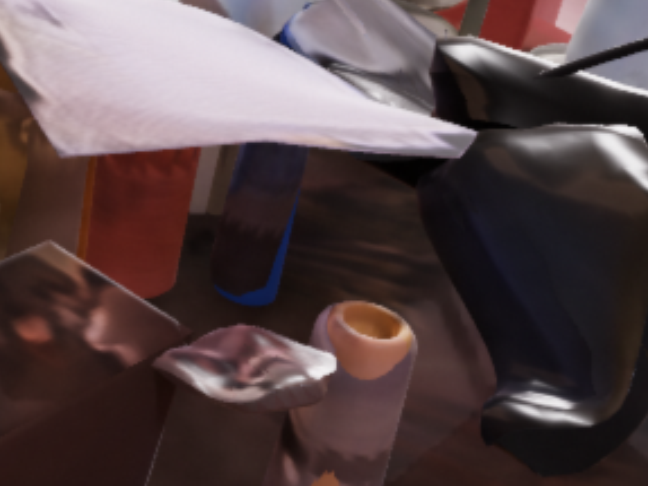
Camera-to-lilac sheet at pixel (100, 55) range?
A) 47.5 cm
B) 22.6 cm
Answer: A
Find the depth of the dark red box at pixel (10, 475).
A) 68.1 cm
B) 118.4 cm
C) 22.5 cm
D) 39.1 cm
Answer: D
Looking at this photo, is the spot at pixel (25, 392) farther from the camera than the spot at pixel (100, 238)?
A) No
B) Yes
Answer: A
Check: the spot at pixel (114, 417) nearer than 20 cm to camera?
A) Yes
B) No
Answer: B
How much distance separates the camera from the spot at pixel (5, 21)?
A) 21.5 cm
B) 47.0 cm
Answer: B
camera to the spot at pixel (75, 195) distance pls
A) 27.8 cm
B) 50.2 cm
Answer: B
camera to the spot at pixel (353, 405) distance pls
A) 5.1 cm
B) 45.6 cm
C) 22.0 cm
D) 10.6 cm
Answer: B
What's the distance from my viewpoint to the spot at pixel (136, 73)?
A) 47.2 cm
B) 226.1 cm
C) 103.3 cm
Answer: A
